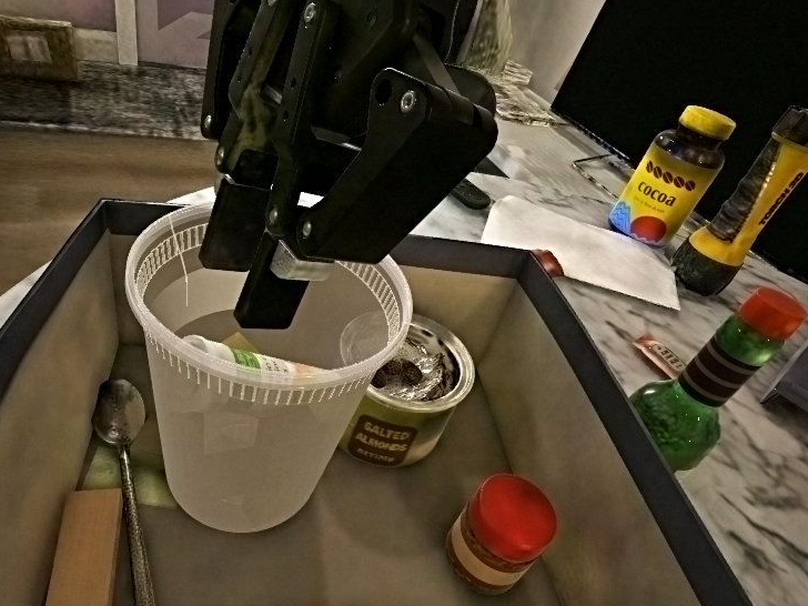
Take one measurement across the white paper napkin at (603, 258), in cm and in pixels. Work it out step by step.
Real size ≈ 22.4 cm
Edge pixels: (488, 217), (675, 284)
Size in the image = √((675 − 488)² + (284 − 217)²) = 199 px
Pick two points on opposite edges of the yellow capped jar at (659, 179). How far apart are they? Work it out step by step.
Real size ≈ 8.1 cm
Edge pixels: (638, 167), (697, 202)
Size in the image = √((697 − 638)² + (202 − 167)²) = 69 px
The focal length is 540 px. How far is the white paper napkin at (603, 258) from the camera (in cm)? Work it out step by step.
Depth = focal length × real size / size in the image = 540 × 22.4 / 199 = 60.8 cm
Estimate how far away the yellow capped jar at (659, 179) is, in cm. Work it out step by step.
Depth = focal length × real size / size in the image = 540 × 8.1 / 69 = 63.4 cm
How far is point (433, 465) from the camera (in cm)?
35.4
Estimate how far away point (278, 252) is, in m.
0.179
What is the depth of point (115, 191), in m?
1.873
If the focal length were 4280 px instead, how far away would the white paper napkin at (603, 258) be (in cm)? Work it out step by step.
Depth = focal length × real size / size in the image = 4280 × 22.4 / 199 = 481.8 cm
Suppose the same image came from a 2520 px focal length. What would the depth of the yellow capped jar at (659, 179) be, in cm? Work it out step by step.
Depth = focal length × real size / size in the image = 2520 × 8.1 / 69 = 295.8 cm
